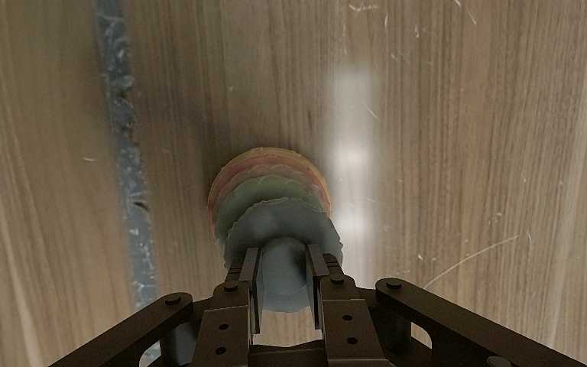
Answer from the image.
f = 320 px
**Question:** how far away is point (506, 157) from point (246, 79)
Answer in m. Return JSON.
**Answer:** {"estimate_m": 0.213}

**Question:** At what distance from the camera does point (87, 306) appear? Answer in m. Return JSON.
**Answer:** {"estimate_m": 0.257}

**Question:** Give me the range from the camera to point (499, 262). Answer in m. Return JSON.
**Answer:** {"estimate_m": 0.272}

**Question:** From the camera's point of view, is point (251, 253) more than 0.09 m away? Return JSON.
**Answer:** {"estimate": true}

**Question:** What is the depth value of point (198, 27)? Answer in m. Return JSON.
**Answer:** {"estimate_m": 0.222}

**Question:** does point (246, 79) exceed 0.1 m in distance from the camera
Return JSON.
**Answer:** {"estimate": true}

